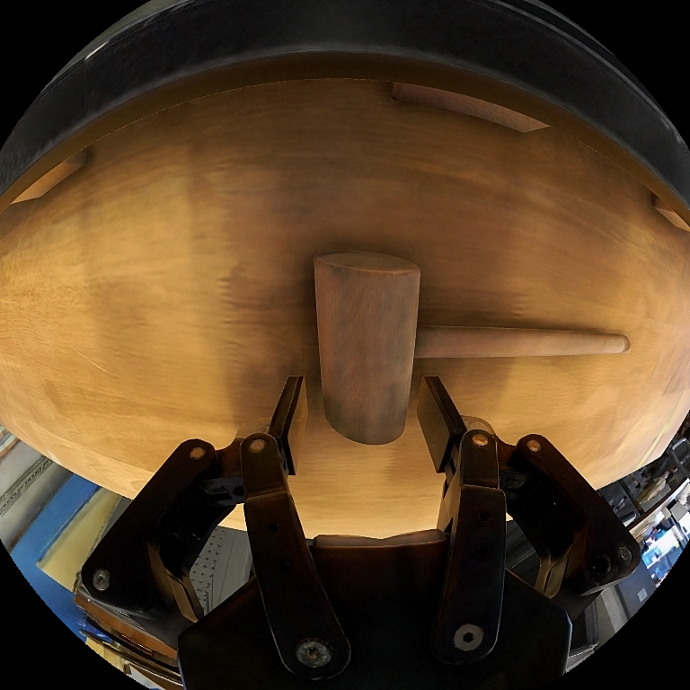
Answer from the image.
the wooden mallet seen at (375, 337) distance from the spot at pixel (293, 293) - 4.4 cm
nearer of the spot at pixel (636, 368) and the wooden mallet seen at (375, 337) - the wooden mallet seen at (375, 337)
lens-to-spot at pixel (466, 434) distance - 7.6 cm
